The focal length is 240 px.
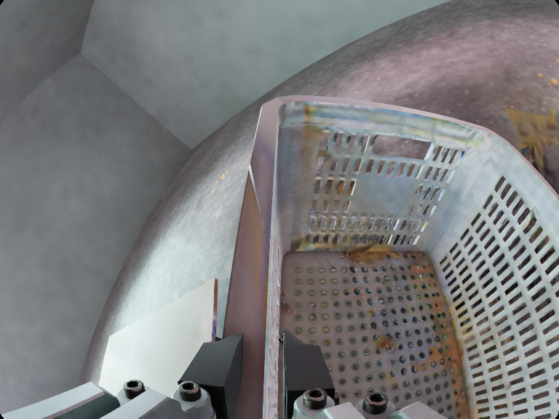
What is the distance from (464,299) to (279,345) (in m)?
0.319

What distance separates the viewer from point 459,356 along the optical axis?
27.0cm

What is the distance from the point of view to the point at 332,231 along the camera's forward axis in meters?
0.394

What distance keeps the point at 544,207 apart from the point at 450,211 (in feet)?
0.631

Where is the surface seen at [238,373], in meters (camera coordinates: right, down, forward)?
(-0.015, 0.059, 0.070)

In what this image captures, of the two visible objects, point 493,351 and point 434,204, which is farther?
point 434,204

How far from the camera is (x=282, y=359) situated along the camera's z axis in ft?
0.988

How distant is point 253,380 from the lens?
0.255ft

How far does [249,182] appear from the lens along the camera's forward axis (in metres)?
0.163

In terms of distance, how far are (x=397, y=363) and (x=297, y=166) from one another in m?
0.331

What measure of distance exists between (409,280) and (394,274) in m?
0.034

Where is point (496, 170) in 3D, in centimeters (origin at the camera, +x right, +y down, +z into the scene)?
(32.2, -5.8, 24.7)

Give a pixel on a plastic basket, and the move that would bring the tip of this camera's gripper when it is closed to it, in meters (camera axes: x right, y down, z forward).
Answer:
[388,198], offset (0.173, -0.078, 0.234)

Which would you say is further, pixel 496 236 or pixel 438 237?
pixel 438 237

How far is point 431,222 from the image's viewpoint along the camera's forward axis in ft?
1.228

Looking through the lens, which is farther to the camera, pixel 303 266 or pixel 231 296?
pixel 303 266

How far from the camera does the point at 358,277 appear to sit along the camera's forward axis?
0.392 m

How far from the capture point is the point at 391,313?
0.343 meters
